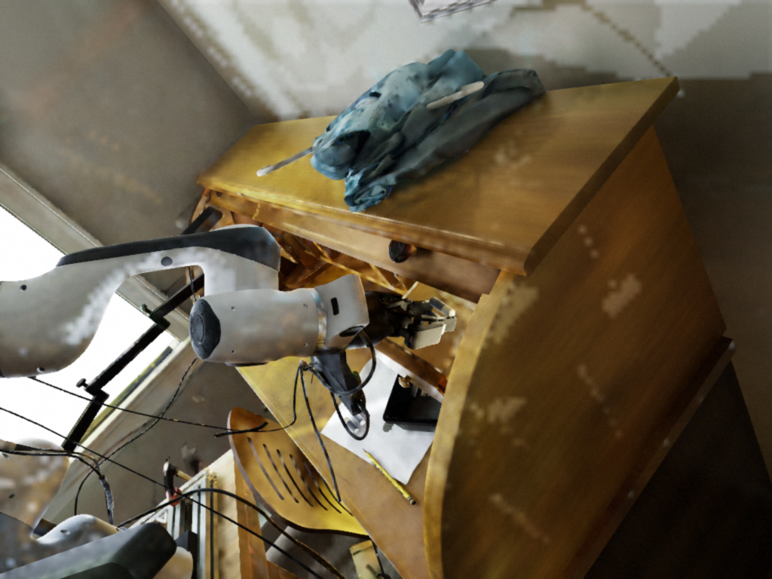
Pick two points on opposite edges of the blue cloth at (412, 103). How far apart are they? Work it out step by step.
Actual span ≈ 13.5 cm
Endpoints: (390, 72), (453, 158)
Span in pixels = √((453 − 390)² + (158 − 72)²) = 107 px
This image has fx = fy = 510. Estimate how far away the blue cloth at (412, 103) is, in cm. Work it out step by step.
Distance from the camera = focal length × actual span / span in pixels = 510 × 13.5 / 107 = 64.3 cm
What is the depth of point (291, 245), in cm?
132.5
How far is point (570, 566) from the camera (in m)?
0.64
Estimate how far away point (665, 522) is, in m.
0.78
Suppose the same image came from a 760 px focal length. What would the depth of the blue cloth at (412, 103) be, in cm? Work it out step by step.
Distance from the camera = focal length × actual span / span in pixels = 760 × 13.5 / 107 = 95.9 cm
